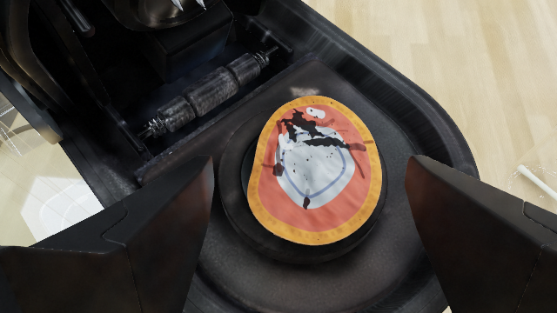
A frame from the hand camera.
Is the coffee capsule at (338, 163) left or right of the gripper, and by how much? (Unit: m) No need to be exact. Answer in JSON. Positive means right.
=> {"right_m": 0.01}
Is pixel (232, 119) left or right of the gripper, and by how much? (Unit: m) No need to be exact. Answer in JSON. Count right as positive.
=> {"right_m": -0.03}
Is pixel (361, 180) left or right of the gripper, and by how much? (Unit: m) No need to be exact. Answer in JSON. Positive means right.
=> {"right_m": 0.02}
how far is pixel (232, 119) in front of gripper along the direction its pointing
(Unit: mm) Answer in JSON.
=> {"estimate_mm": 41}
